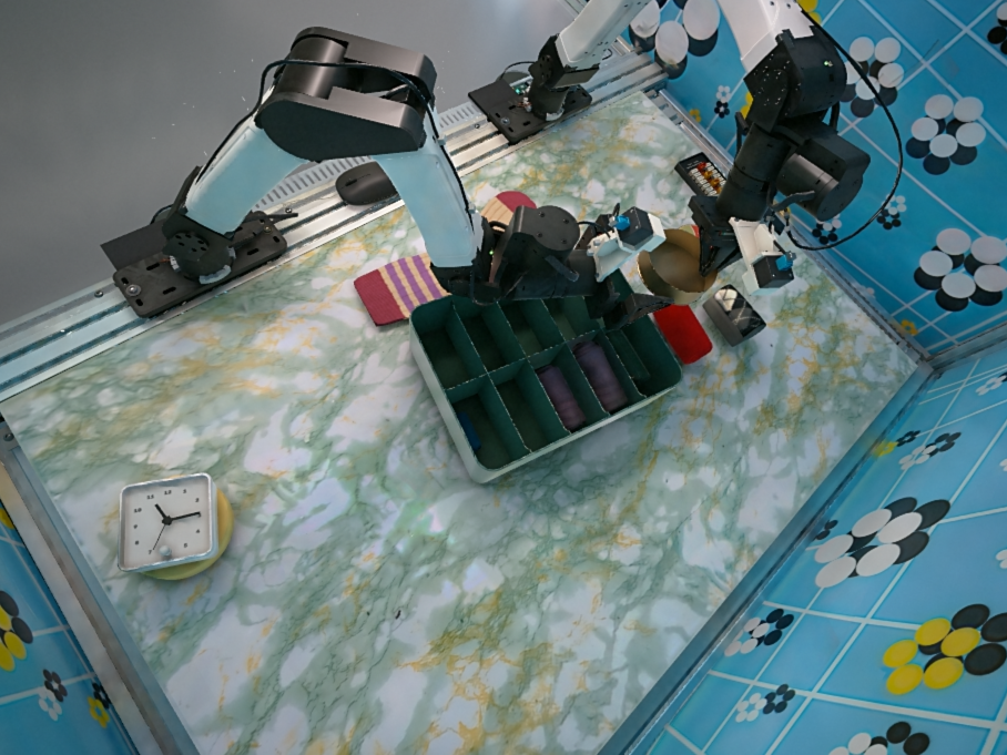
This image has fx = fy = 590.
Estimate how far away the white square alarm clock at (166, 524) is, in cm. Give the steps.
Physical span ≈ 8.4 cm
Endpoints: (159, 480), (173, 565)
Apparent span = √((173 - 159)² + (565 - 480)²) = 86 px
Depth = focal length × physical span / apparent span = 590 × 8.4 / 86 = 57.6 cm
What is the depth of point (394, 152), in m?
0.490
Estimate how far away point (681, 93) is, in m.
1.184
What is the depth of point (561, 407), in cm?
75.9
